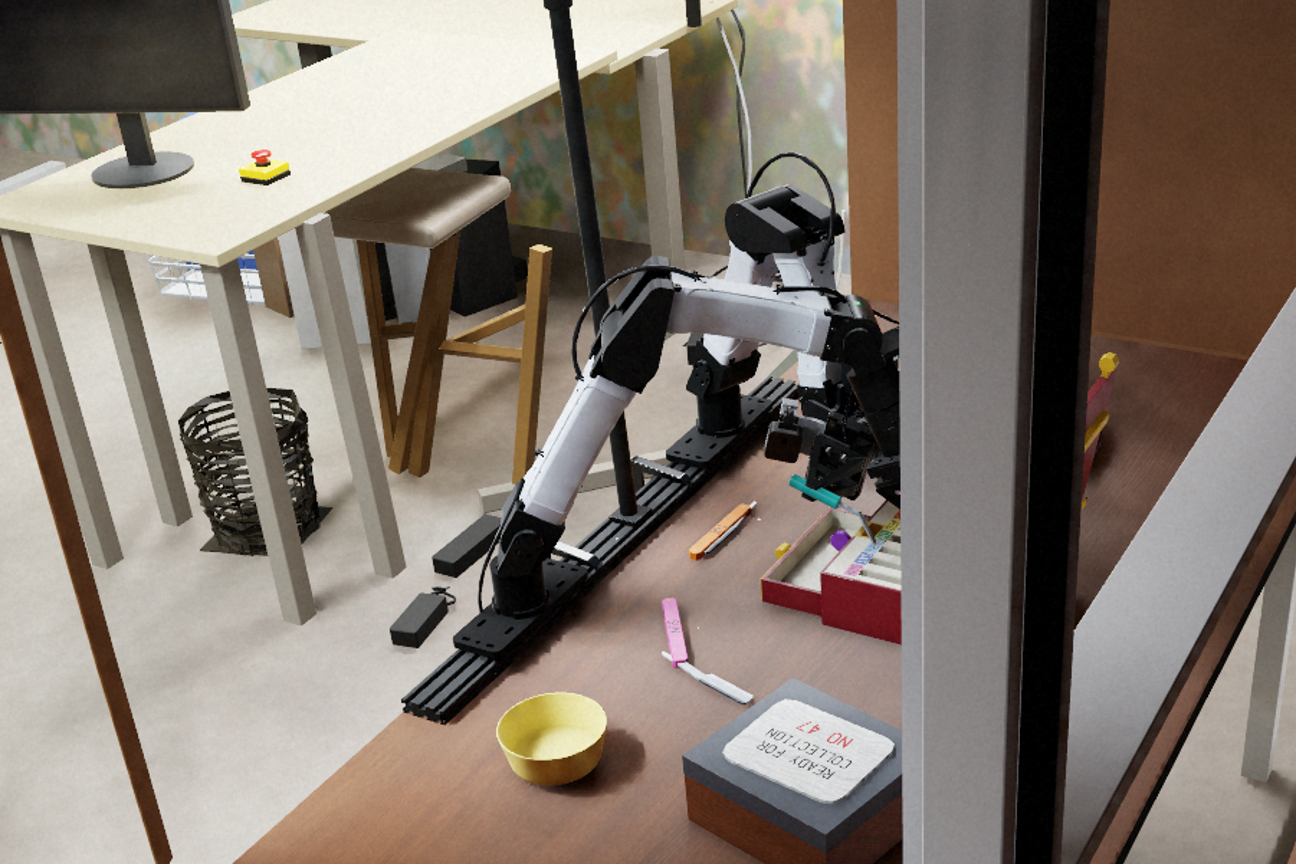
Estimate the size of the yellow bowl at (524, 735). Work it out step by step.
Physical size ~ 11.7 cm
Opposite edges: (497, 738), (603, 738)
Size in pixels = 603 - 497 = 106 px
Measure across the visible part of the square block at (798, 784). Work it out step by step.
Physical size ~ 18.8 cm
Opposite edges: (756, 858), (845, 704)
Size in pixels = sqrt((845 - 756)**2 + (858 - 704)**2) = 178 px
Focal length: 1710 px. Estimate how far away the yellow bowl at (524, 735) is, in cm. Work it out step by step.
Depth = focal length * physical size / size in pixels = 1710 * 11.7 / 106 = 188.7 cm
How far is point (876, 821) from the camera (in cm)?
167.3
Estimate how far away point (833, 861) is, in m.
1.637
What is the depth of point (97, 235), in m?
3.149
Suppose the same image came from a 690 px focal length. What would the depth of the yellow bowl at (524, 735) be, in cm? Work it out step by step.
Depth = focal length * physical size / size in pixels = 690 * 11.7 / 106 = 76.2 cm
